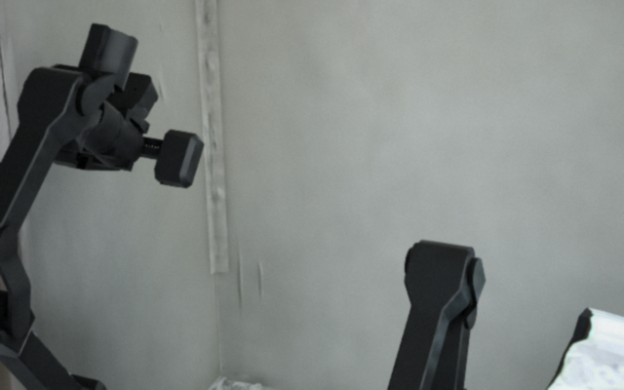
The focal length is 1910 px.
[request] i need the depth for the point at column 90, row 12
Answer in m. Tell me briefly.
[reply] Depth: 2.38 m.
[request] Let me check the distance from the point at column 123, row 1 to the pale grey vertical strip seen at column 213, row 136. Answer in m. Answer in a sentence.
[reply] I'd say 0.35 m.
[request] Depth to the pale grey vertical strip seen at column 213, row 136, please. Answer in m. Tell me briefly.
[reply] 2.74 m or so.
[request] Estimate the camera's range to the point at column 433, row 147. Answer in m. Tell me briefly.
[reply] 2.60 m from the camera.
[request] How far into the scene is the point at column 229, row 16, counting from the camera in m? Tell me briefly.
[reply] Roughly 2.65 m.
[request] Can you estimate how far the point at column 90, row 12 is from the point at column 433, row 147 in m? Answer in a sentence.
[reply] They're about 0.52 m apart.
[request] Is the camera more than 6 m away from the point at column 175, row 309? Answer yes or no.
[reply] no
